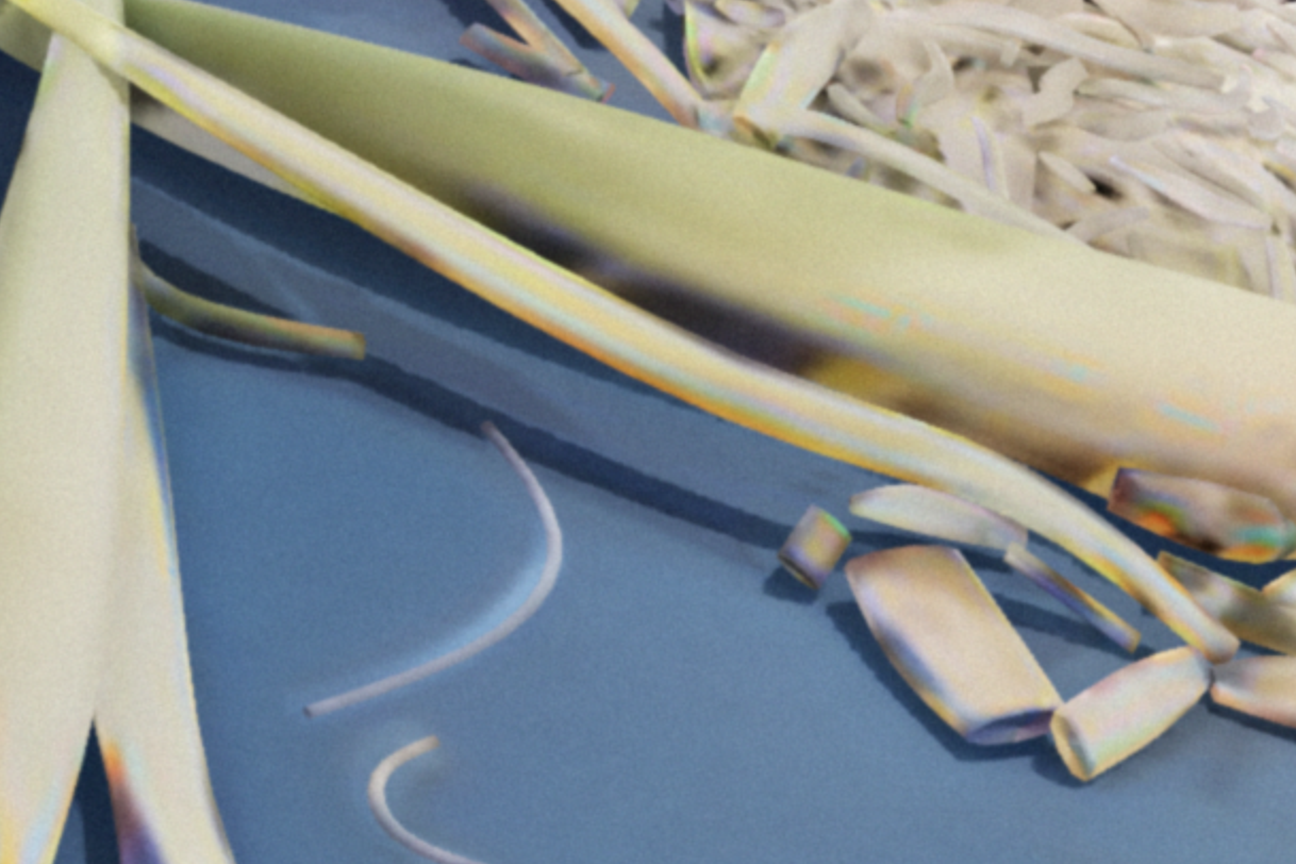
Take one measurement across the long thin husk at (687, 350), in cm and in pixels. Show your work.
Physical size ~ 15.8 cm
Edge pixels: (76, 46), (1206, 609)
Size in pixels = sqrt((1206 - 76)**2 + (609 - 46)**2) = 1262 px
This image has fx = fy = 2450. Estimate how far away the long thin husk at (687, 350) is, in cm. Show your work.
Distance from the camera = focal length * physical size / size in pixels = 2450 * 15.8 / 1262 = 30.7 cm
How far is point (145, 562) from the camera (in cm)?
24.9
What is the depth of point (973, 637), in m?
0.283
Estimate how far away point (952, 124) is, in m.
0.394
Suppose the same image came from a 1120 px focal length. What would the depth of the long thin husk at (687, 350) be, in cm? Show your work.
Distance from the camera = focal length * physical size / size in pixels = 1120 * 15.8 / 1262 = 14.0 cm
